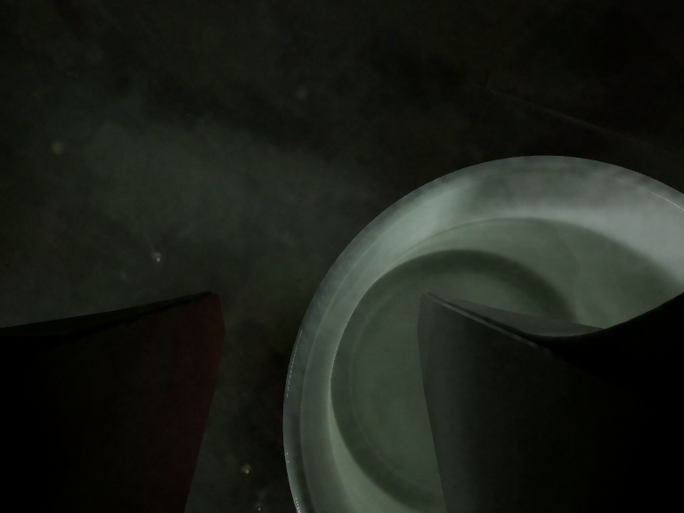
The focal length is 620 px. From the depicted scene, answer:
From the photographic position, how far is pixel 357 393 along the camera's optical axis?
18.9cm

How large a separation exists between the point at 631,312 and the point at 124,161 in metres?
0.158

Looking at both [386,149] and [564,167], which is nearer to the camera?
[564,167]

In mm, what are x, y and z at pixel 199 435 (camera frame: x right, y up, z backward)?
(-25, -32, -111)

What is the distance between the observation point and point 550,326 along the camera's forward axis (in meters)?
0.069

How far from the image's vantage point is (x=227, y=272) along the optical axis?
20.1cm

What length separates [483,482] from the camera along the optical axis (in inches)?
3.09

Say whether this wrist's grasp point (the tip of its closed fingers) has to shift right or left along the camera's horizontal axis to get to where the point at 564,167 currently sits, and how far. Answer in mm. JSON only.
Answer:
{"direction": "right", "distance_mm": 44}

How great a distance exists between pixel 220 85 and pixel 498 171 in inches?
4.99

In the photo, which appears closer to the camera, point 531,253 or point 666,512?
point 666,512

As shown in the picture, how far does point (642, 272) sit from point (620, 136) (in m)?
0.091

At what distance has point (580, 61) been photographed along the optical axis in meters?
0.210

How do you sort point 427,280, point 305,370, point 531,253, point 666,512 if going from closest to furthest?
point 666,512 → point 305,370 → point 531,253 → point 427,280

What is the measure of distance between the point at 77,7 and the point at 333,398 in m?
0.156

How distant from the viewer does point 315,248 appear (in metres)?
0.202

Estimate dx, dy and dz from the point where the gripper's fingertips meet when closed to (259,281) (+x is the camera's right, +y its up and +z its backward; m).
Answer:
(-0.022, 0.003, -0.073)

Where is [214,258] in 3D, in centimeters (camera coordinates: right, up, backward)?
(-4.1, -0.1, -20.2)

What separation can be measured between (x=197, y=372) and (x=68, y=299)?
0.112 m

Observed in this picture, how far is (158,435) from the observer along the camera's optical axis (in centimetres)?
8.8

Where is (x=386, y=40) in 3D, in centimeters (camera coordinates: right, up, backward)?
(1.5, 7.3, -21.0)

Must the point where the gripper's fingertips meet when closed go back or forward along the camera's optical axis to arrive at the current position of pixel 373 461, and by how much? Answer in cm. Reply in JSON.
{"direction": "forward", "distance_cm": 5.9}

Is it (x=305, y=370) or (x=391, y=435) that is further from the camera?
(x=391, y=435)

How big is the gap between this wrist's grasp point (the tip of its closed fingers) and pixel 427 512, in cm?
8.8

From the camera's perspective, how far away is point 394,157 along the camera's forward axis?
0.675 feet

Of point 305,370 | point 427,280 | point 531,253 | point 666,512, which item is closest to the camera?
point 666,512

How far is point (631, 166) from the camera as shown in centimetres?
20.6

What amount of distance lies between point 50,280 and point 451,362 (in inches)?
6.05
